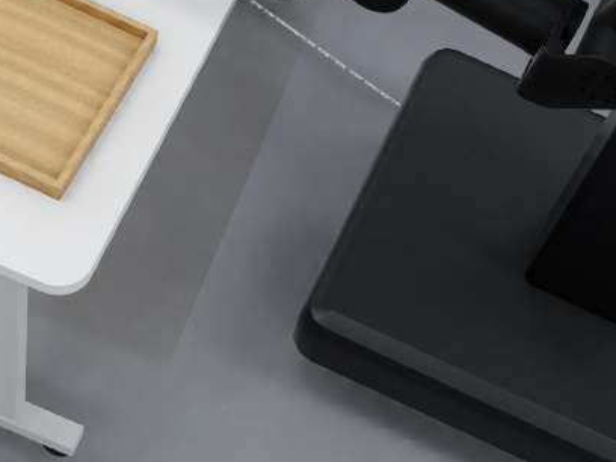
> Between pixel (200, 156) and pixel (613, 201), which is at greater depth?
Pixel (200, 156)
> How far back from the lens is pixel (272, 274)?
Approx. 2.55 m
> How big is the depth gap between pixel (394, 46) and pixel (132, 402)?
Approx. 0.41 m
